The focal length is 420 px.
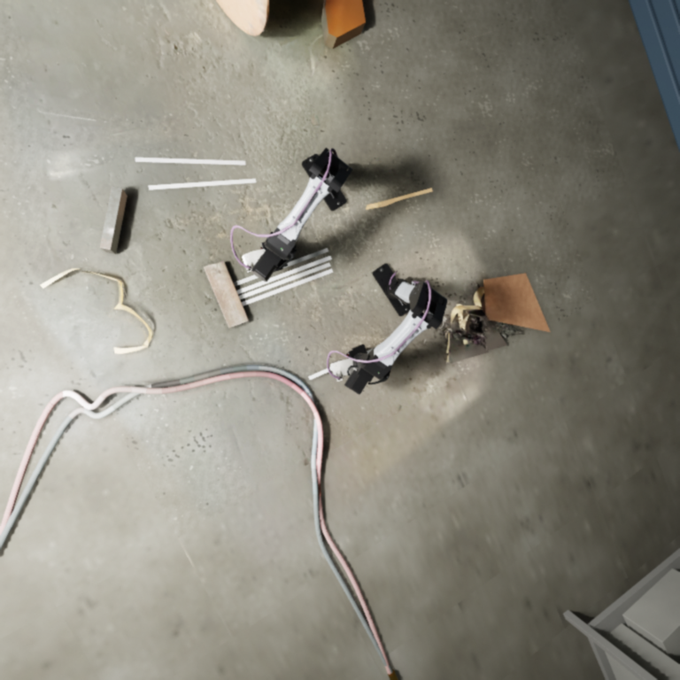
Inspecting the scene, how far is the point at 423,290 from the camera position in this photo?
116.1 cm

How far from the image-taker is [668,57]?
1.848 metres

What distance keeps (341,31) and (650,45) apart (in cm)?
147.5

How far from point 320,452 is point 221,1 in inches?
60.96

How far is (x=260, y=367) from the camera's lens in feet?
4.671

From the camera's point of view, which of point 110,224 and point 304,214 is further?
point 110,224

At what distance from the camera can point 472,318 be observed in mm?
1657

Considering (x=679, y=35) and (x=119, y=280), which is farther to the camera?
(x=679, y=35)

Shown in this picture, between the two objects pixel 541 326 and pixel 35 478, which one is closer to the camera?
pixel 35 478

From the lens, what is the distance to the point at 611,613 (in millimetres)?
1718

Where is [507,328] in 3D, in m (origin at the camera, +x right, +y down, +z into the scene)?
(0.680, -0.048, 1.691)

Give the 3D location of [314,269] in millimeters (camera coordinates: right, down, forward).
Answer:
(-90, -251, 1492)

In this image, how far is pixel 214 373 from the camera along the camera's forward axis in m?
1.383

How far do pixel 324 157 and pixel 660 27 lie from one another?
72.36 inches

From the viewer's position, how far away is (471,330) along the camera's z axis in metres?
1.637

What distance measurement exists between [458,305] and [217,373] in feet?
3.055

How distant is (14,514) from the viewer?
1.229 meters
